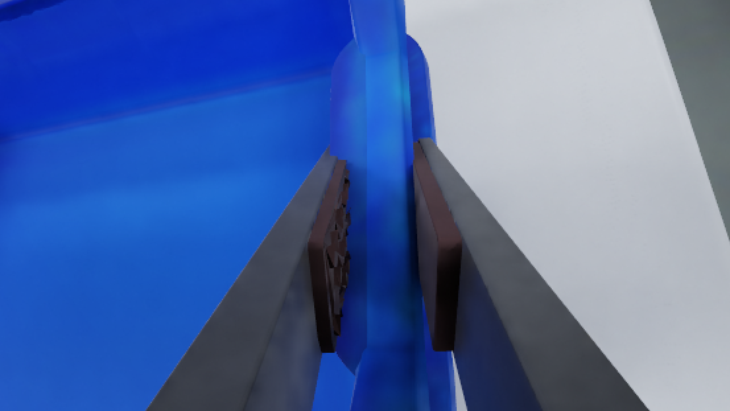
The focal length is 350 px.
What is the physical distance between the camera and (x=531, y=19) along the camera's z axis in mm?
248

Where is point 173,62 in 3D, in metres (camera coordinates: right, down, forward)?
(-0.096, -0.072, 0.181)

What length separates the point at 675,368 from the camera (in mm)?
166

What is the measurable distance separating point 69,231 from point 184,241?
0.08 m

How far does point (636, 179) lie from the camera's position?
0.645ft

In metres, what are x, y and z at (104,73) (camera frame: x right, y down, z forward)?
(-0.136, -0.069, 0.189)

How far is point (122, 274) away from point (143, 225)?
0.084ft

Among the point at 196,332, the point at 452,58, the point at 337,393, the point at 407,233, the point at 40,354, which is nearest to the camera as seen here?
the point at 407,233

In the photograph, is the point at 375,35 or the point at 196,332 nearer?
the point at 375,35

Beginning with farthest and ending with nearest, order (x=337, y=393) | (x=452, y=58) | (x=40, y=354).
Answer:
1. (x=452, y=58)
2. (x=40, y=354)
3. (x=337, y=393)

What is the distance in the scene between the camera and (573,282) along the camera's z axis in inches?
7.46

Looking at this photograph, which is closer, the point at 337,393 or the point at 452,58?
the point at 337,393

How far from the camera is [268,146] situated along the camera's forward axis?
175 millimetres

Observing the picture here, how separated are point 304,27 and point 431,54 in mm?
132

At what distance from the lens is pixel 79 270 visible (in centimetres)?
18.5

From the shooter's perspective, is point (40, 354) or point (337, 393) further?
point (40, 354)

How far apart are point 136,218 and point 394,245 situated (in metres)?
0.17

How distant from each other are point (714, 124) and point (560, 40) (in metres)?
1.00

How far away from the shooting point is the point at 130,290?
0.17m

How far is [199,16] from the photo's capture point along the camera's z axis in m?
0.16

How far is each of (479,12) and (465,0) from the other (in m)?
0.02

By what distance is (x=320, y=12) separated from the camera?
15.3 centimetres

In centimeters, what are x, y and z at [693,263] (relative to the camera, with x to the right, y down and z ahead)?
(16.8, 3.0, 17.7)
